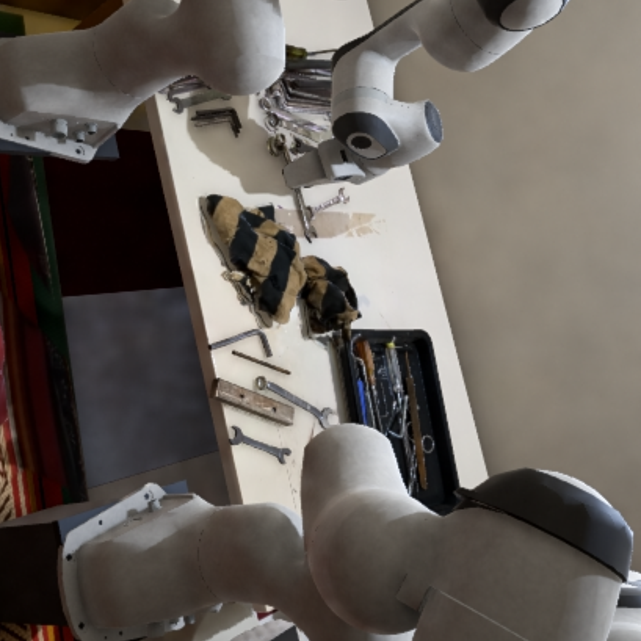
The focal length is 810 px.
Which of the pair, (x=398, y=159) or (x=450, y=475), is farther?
(x=450, y=475)

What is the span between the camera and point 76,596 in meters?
0.972

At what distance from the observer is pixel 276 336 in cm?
135.1

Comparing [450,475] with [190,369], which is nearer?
[450,475]

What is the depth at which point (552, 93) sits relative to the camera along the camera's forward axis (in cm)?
158.6

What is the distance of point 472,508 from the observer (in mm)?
573

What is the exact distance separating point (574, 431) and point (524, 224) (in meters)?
0.418

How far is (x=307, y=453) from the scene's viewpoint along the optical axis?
0.872 metres

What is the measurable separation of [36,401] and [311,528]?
77.4cm

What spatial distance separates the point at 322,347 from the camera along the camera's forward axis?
1433mm

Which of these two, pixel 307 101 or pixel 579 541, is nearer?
pixel 579 541

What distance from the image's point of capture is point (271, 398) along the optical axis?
1.290 m

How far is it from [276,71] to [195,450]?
0.969 metres

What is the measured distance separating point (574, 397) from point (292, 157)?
2.359ft

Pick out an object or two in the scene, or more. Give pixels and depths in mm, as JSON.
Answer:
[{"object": "rectangular block", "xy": [245, 395], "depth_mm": 1247}]

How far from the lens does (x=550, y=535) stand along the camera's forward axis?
529mm

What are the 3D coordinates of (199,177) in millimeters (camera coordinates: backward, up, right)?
(-1295, 230, -195)

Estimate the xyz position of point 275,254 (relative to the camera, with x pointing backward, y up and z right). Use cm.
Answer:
(-131.2, 10.7, -7.4)
